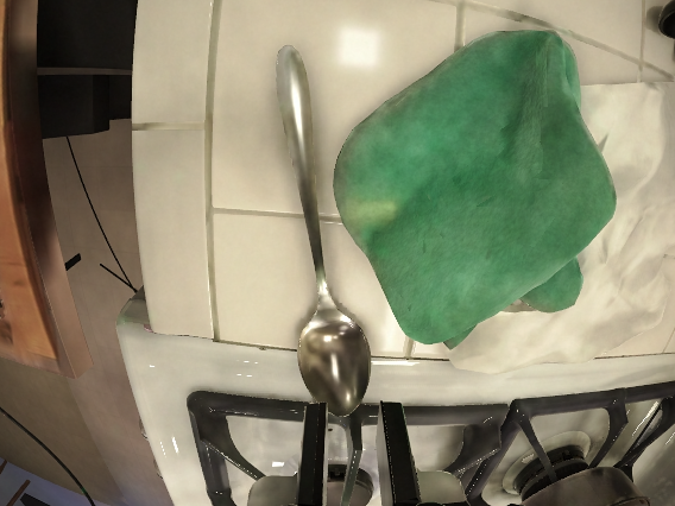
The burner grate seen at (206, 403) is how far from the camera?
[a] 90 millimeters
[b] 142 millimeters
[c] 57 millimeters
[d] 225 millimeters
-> d
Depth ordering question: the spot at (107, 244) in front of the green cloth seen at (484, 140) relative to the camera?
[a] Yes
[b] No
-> b
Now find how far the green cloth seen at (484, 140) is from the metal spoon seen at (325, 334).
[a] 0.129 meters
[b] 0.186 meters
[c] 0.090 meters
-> a
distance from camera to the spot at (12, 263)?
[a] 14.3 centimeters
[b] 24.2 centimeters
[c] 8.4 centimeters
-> b
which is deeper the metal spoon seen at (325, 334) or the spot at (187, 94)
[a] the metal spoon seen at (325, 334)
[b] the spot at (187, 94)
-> a
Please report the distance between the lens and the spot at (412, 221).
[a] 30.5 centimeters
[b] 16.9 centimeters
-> b
